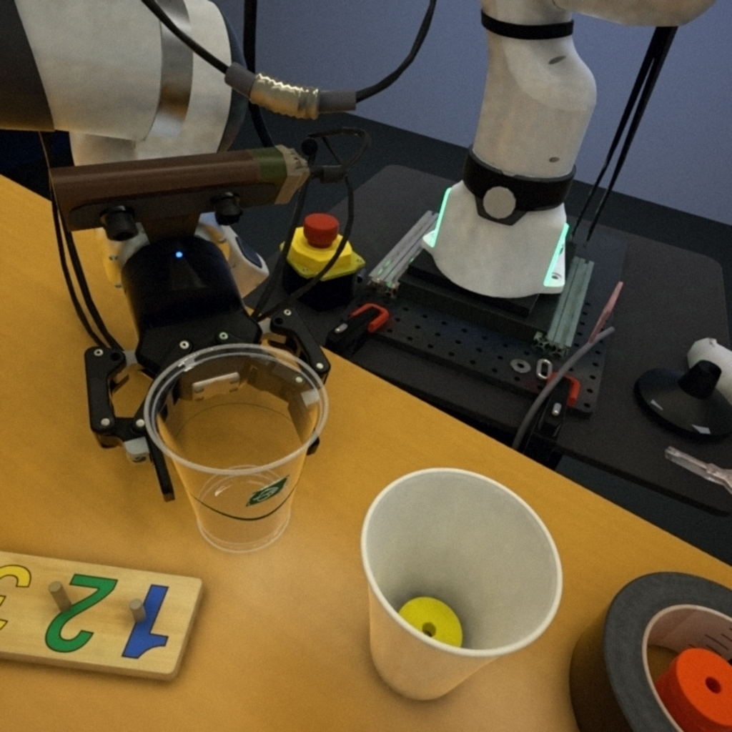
**Tell me the distance from the camera to the cable at [563, 368]. (in millimetres)**
The estimated depth of the cable at [563, 368] from the camera is 571 millimetres.

**dist the clear plastic cup at [217, 424] to pixel [312, 356] in millimetres?**
The actual distance between the clear plastic cup at [217, 424] and pixel [312, 356] is close to 77 millimetres.

**What distance is the wooden number board at [140, 642] from the camera at in millimetres?**
The wooden number board at [140, 642] lies at roughly 286 millimetres from the camera.

**How far is the clear plastic cup at [217, 424] from me, looking through this camera in millimetres?**
From the viewpoint of this photo, the clear plastic cup at [217, 424] is 348 millimetres away.

**Looking at this photo, what's the depth of the white cup at [515, 574] in millimetres?**
From where the picture was taken, the white cup at [515, 574] is about 271 millimetres away.

